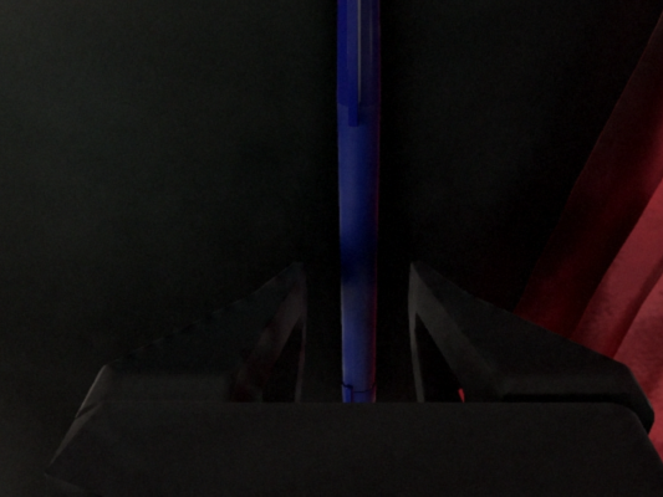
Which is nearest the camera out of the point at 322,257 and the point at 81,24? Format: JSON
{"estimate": "point at 81,24"}
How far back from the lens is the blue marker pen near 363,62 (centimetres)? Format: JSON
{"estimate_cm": 11.8}
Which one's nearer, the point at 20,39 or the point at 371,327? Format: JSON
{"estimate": "point at 20,39"}
